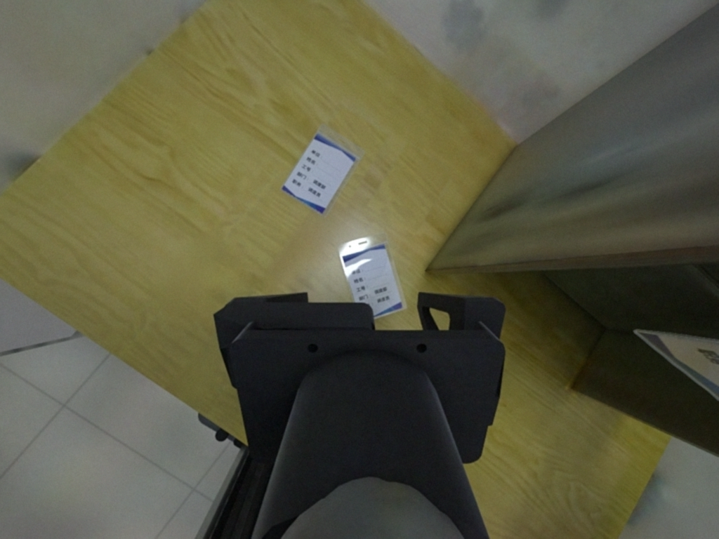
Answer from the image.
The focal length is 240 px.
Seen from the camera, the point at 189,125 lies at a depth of 12.7 inches.
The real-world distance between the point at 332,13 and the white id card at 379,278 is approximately 16.1 inches.
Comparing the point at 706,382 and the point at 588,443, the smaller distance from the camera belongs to the point at 706,382.
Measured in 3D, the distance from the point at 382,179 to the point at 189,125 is 10.9 inches.
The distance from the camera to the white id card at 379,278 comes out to 13.7 inches.
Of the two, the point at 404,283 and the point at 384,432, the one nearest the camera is the point at 384,432.
